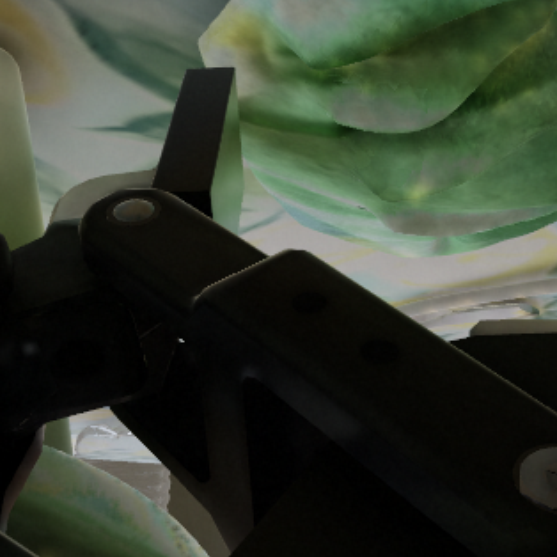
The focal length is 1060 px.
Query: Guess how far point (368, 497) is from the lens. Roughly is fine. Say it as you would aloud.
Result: Nine centimetres.
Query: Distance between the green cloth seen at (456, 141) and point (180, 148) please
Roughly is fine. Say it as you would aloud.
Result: Seven centimetres.
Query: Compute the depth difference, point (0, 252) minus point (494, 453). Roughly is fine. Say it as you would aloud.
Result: Three centimetres.
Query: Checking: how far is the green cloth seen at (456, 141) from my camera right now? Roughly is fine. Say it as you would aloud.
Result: Eighteen centimetres.
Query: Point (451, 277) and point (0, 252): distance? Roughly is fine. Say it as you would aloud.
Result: Twenty-eight centimetres.
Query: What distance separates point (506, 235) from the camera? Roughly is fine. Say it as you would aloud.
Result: Twenty-nine centimetres.
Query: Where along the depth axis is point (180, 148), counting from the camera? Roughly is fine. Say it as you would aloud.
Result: Thirteen centimetres.
